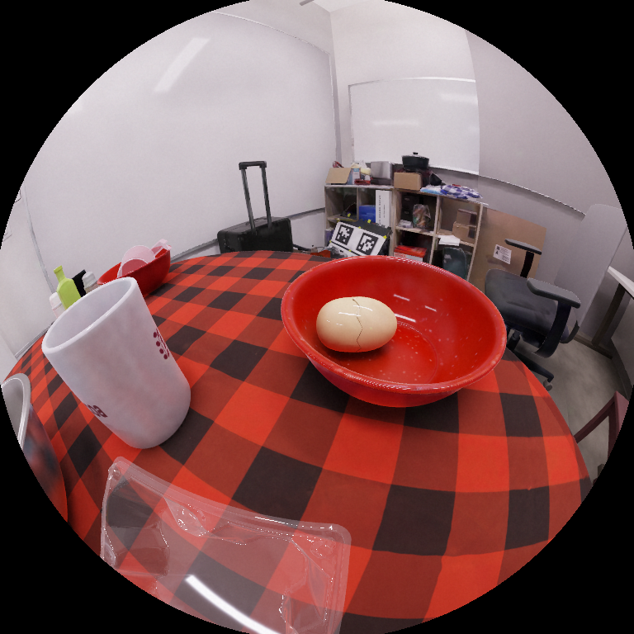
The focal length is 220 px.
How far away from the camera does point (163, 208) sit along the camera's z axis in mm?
924

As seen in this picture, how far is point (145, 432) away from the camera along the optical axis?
102 millimetres

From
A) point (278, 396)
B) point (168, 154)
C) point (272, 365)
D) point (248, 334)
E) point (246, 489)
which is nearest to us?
point (246, 489)

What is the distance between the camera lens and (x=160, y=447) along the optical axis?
11.1 centimetres

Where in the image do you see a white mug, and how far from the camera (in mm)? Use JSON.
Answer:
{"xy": [111, 347], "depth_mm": 78}

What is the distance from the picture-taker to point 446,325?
0.18 m

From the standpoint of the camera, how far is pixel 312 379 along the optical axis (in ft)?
0.54

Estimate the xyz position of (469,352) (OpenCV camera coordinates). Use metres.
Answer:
(0.118, 0.027, 0.143)

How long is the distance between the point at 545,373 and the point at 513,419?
1.31 metres

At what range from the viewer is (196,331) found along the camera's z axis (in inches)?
8.70

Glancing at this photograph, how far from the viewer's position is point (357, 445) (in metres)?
0.12

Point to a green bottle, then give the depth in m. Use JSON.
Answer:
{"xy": [68, 297], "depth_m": 0.225}

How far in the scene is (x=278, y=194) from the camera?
1.54 meters

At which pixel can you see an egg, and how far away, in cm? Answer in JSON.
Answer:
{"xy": [375, 310], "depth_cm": 15.7}

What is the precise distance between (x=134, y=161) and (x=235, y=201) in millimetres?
731

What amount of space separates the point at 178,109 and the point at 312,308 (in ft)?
4.85

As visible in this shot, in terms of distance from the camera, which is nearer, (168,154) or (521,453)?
(521,453)

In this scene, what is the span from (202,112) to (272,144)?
59.8 centimetres

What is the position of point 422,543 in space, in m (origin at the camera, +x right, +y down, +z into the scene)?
(0.054, 0.116, 0.062)

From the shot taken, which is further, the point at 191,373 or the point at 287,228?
the point at 287,228
